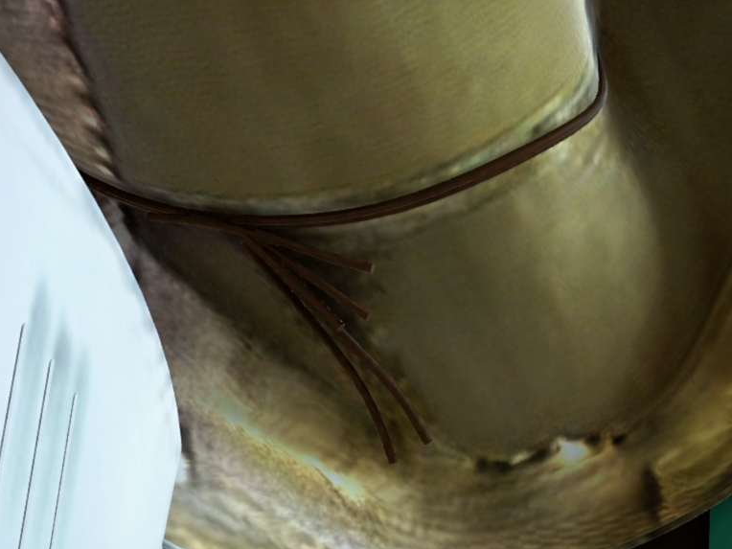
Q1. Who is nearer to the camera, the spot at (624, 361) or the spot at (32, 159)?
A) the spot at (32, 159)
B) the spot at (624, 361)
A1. A

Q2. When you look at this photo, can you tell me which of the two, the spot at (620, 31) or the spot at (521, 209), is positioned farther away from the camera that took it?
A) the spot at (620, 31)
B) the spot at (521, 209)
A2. A

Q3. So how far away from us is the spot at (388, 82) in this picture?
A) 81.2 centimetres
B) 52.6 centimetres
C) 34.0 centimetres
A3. C

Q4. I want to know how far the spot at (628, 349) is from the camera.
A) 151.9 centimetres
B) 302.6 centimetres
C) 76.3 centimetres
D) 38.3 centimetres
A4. D

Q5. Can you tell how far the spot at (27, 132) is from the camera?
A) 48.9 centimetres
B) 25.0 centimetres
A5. B

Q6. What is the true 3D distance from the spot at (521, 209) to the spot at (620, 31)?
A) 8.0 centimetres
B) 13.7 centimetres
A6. A

